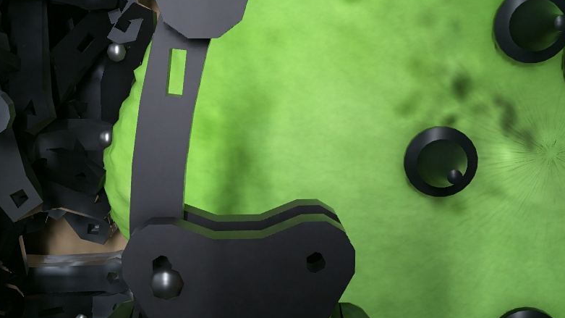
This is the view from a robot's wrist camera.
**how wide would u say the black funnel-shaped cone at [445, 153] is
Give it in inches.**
0.6 inches

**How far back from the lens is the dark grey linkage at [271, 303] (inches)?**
3.0 inches

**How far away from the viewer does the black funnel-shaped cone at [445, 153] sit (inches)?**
5.0 inches

